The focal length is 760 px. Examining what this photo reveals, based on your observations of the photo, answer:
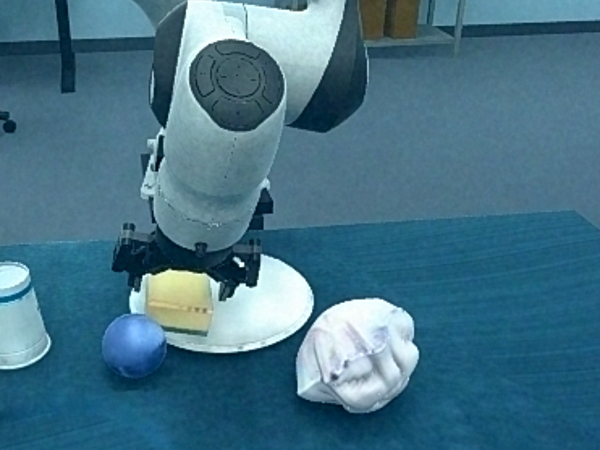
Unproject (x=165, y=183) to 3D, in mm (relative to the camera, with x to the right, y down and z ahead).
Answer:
(-109, -33, 609)

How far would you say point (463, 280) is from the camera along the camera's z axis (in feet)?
3.036

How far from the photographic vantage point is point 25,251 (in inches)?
36.92

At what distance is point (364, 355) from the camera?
645mm

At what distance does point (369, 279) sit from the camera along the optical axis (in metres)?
0.918

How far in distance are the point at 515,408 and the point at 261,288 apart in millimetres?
309

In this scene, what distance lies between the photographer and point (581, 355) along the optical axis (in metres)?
0.805

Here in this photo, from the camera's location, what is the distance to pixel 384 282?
0.913 metres

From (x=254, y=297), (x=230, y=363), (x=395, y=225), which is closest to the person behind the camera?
(x=230, y=363)

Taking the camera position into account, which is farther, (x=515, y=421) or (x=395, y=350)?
(x=515, y=421)

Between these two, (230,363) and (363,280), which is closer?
(230,363)

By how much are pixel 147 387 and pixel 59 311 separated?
0.171 m

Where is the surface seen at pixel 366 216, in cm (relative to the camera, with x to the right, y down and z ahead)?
(23.1, -3.1, 268.7)

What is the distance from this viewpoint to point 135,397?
2.325 ft

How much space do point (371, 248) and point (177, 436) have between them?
409 millimetres

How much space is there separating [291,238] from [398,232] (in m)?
0.146

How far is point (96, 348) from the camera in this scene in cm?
77.1
